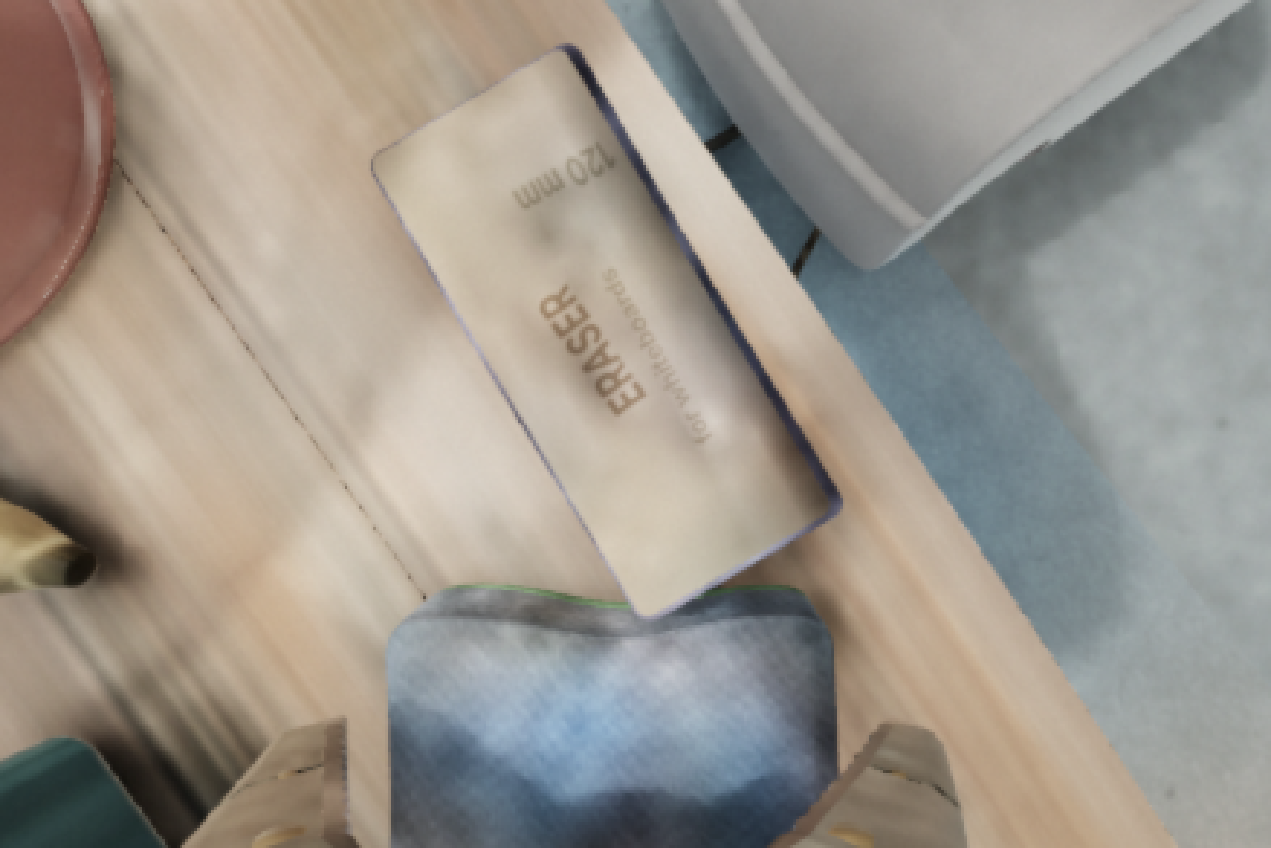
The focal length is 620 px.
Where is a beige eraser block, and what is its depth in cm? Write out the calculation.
Position in the image: (513, 224)
Edge pixels: (468, 98), (743, 569)
Apparent size = sqrt((743 - 468)^2 + (569 - 98)^2) = 545 px
True size: about 12.6 cm
Depth = focal length * true size / apparent size = 620 * 12.6 / 545 = 14.3 cm
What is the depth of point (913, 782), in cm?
11.5
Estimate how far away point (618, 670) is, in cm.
15.4
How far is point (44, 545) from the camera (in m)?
0.170
